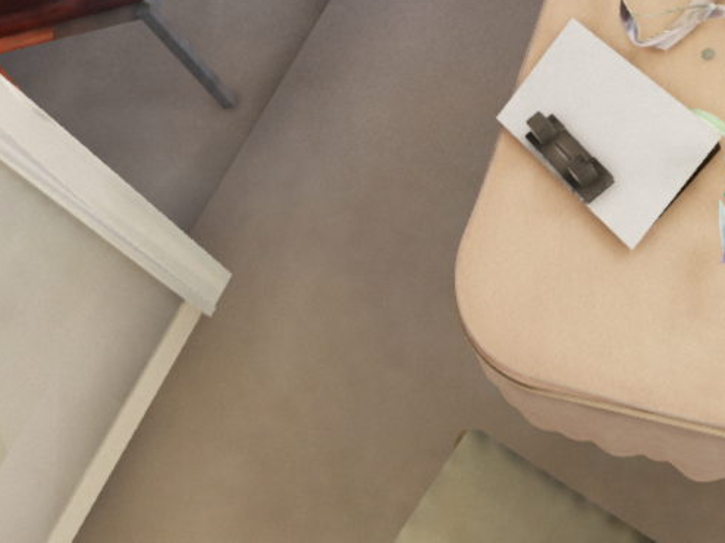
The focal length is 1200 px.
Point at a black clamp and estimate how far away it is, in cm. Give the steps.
Location: (567, 165)
Edge pixels: (530, 117), (602, 192)
Apparent span = √((602 - 530)² + (192 - 117)²) = 104 px
True span ≈ 14.0 cm
Depth = focal length × true span / apparent span = 1200 × 14.0 / 104 = 161.5 cm
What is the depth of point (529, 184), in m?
1.64
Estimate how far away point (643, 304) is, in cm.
151.4
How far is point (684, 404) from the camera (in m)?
1.44
